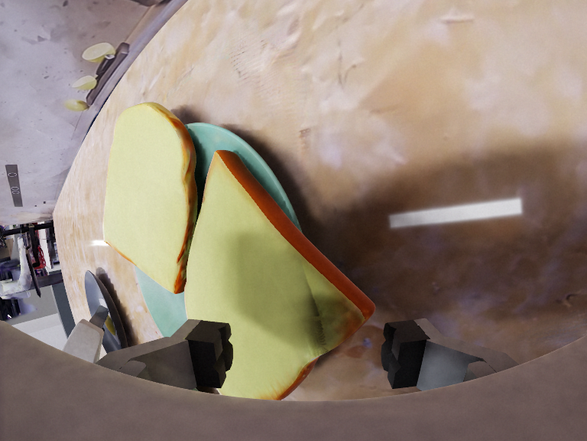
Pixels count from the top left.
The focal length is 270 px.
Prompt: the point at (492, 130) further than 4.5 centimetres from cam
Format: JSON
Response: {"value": true}

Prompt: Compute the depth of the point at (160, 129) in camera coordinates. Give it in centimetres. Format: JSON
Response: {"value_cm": 13.6}

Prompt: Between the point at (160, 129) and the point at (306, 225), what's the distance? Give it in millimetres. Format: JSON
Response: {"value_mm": 101}

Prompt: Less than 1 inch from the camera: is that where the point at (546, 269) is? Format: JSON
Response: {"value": false}

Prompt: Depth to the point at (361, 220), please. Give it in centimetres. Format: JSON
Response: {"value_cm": 11.5}

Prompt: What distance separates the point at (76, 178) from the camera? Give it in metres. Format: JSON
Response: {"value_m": 0.406}

